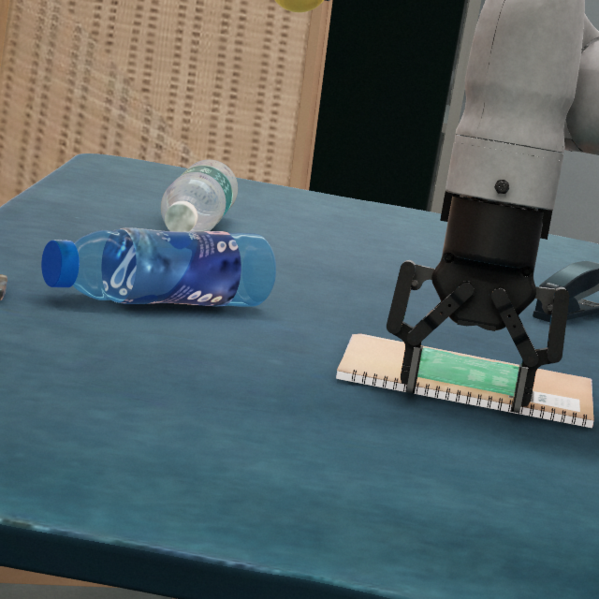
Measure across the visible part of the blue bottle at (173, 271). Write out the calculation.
Physical size ≈ 6.4 cm
Edge pixels: (173, 303), (175, 231)
Size in pixels = √((175 − 173)² + (303 − 231)²) = 72 px
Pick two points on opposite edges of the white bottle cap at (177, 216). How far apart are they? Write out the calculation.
Physical size ≈ 3.4 cm
Edge pixels: (164, 216), (197, 216)
Size in pixels = 197 − 164 = 33 px
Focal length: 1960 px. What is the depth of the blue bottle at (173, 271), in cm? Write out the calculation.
Depth = focal length × physical size / size in pixels = 1960 × 6.4 / 72 = 174.2 cm
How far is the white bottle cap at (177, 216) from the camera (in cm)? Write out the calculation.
Depth = focal length × physical size / size in pixels = 1960 × 3.4 / 33 = 201.9 cm
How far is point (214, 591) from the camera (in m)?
1.157
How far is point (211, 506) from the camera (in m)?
1.250
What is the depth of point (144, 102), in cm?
269.1
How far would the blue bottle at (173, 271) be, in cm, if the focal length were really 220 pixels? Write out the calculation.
Depth = focal length × physical size / size in pixels = 220 × 6.4 / 72 = 19.6 cm
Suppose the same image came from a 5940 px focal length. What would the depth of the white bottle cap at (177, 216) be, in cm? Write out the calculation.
Depth = focal length × physical size / size in pixels = 5940 × 3.4 / 33 = 612.0 cm
